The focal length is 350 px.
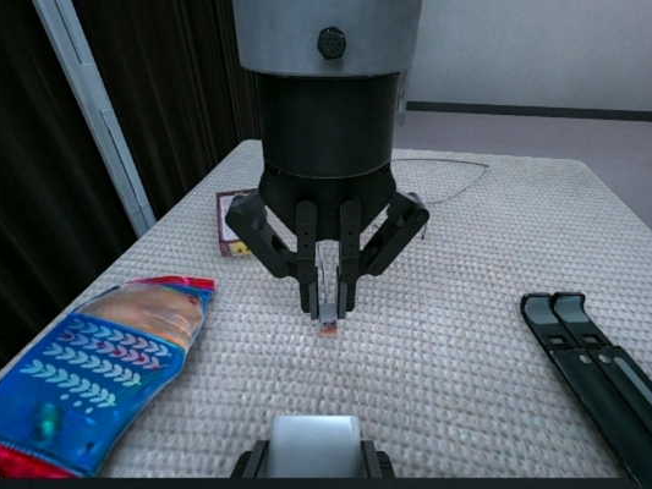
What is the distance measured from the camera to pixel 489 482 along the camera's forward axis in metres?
0.043

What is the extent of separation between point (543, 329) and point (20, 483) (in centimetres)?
35.6

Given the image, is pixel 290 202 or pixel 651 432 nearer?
pixel 290 202

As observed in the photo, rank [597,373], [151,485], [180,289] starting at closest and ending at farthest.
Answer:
1. [151,485]
2. [597,373]
3. [180,289]

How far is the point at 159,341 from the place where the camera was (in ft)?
0.811

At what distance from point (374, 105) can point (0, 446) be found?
29.6 cm

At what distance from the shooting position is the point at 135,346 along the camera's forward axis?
0.243 m

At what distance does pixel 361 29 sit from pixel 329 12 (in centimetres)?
1.4

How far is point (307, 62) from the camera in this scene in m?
0.141

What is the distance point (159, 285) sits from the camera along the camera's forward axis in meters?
0.328

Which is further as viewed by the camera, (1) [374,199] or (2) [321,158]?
(1) [374,199]

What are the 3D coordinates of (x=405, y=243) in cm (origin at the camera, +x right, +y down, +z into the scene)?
(5.3, -0.1, 22.8)

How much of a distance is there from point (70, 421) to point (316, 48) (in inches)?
10.08

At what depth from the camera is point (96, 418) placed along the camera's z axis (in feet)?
0.723

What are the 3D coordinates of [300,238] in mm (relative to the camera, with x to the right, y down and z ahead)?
(-16, -4, 218)

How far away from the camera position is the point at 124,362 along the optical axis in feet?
0.770

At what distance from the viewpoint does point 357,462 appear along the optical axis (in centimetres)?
17.4
